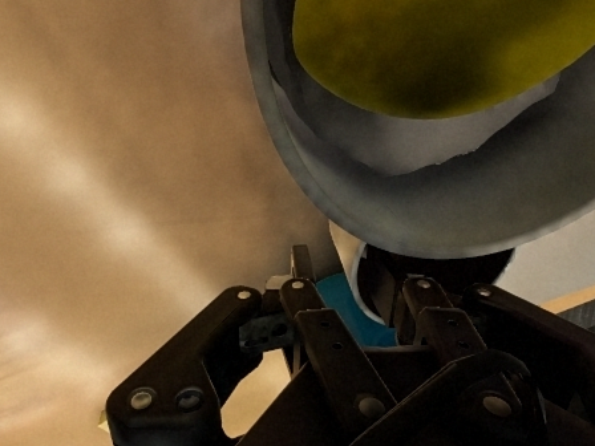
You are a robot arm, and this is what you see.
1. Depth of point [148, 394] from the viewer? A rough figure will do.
The camera sees point [148, 394] at a depth of 3 in.
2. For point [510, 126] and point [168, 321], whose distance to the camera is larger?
In this photo, of point [510, 126] and point [168, 321], the more distant one is point [168, 321].
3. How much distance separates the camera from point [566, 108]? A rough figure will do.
Along the camera's viewing axis, point [566, 108] is 4 in out.
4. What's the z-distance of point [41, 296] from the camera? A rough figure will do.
Measured from the camera, point [41, 296] is 8 in away.
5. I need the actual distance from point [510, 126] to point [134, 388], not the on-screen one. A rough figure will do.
Taking depth into account, point [510, 126] and point [134, 388] are 5 in apart.
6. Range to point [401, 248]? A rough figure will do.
The depth of point [401, 248] is 3 in.
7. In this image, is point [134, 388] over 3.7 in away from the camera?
Nope
